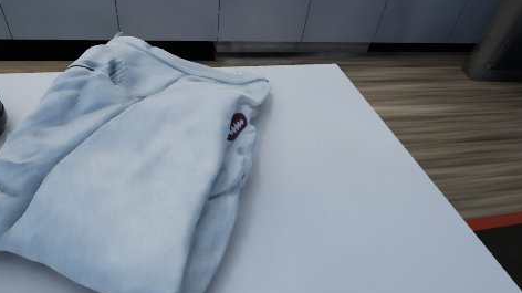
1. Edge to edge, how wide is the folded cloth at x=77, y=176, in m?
0.169 metres
